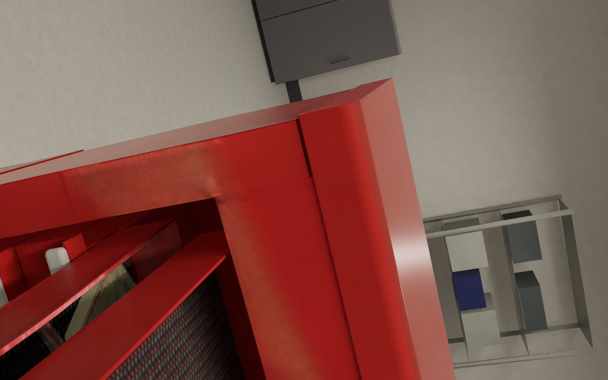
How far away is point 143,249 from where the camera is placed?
1.152ft

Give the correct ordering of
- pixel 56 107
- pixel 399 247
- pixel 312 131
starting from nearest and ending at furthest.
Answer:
pixel 312 131, pixel 399 247, pixel 56 107

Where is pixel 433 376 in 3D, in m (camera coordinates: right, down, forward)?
(0.077, 0.111, 0.356)

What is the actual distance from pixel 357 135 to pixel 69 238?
0.162 m

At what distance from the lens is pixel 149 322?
0.221 metres

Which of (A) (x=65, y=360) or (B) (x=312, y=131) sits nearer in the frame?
(A) (x=65, y=360)

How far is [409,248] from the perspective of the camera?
361 millimetres

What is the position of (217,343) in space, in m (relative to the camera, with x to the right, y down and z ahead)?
(-0.050, 0.088, 0.342)

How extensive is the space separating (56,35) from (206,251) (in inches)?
70.06

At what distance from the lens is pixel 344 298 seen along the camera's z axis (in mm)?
282

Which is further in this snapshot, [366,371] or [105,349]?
[366,371]

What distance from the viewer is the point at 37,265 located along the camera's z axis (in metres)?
0.330

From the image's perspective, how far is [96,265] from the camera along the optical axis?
0.931 ft

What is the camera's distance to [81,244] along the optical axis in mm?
320

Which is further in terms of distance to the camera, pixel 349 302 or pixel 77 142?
pixel 77 142

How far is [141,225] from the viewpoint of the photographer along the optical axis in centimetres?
34.5

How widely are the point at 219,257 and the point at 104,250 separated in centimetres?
6.5

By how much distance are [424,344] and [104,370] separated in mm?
204

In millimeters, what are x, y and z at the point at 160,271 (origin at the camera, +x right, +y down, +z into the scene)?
(-70, 40, 292)

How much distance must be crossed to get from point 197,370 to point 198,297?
39 millimetres

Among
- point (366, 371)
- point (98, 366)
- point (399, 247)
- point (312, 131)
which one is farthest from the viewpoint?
point (399, 247)

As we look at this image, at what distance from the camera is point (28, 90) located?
1677mm

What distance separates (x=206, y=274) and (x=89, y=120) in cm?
181.5
